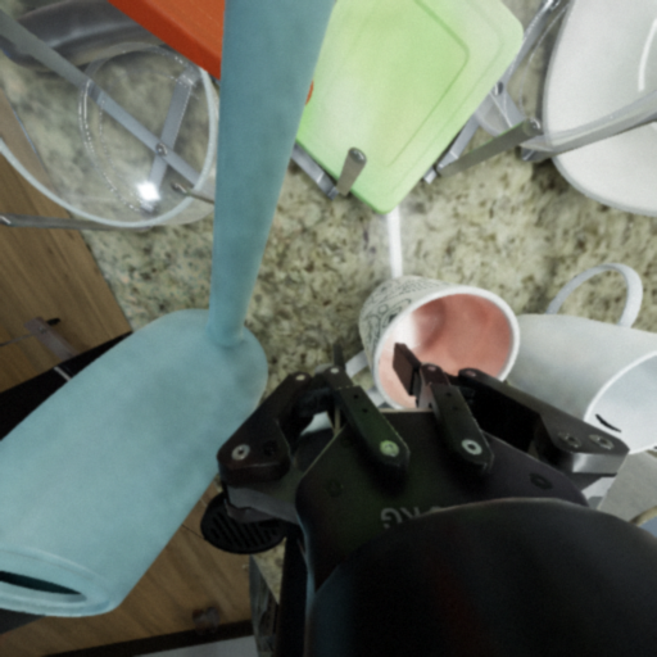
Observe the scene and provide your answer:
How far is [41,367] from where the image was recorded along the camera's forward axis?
115.7 centimetres

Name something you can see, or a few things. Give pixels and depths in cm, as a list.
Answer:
- light blue watering can (128,424): 10.9 cm

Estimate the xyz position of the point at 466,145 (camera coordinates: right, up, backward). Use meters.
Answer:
(0.113, 0.149, -0.180)

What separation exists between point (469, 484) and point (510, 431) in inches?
2.27

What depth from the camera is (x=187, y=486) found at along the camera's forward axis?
0.120m

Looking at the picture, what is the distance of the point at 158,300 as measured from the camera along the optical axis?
0.218m

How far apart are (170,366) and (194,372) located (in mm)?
14

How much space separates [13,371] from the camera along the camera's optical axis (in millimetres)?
1156

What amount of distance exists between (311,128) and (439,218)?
132mm

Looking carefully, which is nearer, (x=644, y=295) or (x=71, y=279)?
(x=644, y=295)

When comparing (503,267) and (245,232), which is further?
(503,267)

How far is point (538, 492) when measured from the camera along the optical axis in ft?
0.203

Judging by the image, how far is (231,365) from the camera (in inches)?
6.85

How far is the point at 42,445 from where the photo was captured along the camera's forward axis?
0.093m

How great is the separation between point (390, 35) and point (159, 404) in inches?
10.33

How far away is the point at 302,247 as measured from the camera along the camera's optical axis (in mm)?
208

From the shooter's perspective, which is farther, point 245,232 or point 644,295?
point 644,295

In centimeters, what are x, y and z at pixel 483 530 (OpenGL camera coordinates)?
(2.3, -3.0, -3.3)
